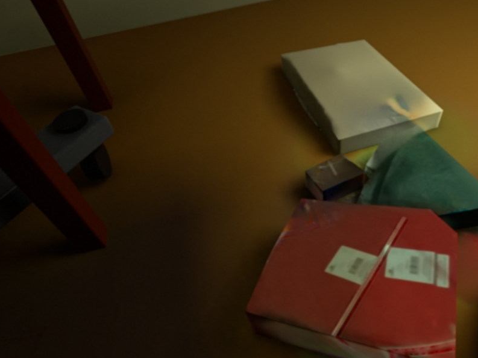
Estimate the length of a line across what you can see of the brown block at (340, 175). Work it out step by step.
Actual size ≈ 9.1 cm
Edges: (309, 191), (359, 167)
Size in pixels = sqrt((359 - 309)^2 + (191 - 167)^2) = 55 px
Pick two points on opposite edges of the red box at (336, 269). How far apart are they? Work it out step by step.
Actual size ≈ 22.5 cm
Edges: (271, 251), (456, 304)
Size in pixels = sqrt((456 - 271)^2 + (304 - 251)^2) = 192 px
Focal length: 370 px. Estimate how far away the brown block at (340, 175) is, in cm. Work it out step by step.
Depth = focal length * actual size / size in pixels = 370 * 9.1 / 55 = 61.2 cm
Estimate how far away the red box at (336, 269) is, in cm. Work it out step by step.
Depth = focal length * actual size / size in pixels = 370 * 22.5 / 192 = 43.4 cm
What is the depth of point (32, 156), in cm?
45.9
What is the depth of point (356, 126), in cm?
66.4
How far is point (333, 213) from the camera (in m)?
0.52
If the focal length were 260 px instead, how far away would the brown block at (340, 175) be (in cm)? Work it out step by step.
Depth = focal length * actual size / size in pixels = 260 * 9.1 / 55 = 43.0 cm
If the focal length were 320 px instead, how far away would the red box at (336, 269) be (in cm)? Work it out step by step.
Depth = focal length * actual size / size in pixels = 320 * 22.5 / 192 = 37.5 cm
